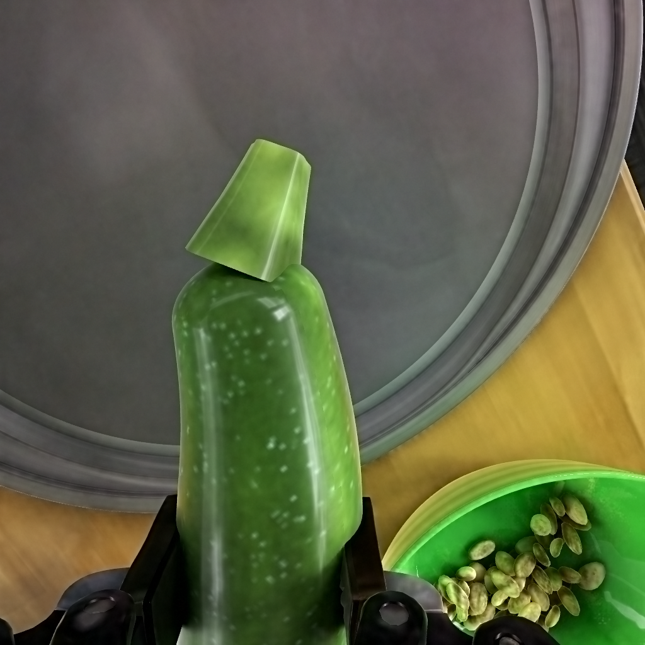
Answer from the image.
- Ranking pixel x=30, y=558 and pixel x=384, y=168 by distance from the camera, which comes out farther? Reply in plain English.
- Pixel x=30, y=558 is further.
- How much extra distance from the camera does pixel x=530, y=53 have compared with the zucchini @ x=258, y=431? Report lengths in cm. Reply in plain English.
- 10.2 cm, approximately.
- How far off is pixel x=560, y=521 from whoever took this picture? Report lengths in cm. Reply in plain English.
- It's about 24.6 cm away.
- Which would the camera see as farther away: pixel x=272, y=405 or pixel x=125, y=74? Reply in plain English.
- Looks like pixel x=125, y=74.
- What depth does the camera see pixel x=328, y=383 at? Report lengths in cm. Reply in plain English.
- Looks like 10.8 cm.
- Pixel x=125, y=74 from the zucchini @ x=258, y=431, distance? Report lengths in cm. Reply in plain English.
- Approximately 16.7 cm.
